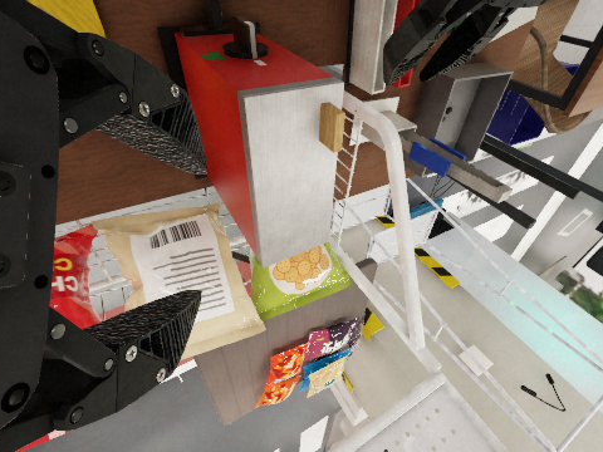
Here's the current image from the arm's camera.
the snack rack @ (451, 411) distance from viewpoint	0.372 metres
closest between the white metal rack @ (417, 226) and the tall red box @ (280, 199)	the tall red box
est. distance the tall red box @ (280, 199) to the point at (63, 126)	0.181 metres
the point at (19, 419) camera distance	0.088 metres
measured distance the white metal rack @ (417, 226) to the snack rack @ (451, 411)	1.497 metres
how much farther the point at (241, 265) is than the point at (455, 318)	0.289 metres
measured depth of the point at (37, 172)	0.070 metres
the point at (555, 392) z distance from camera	1.370 metres
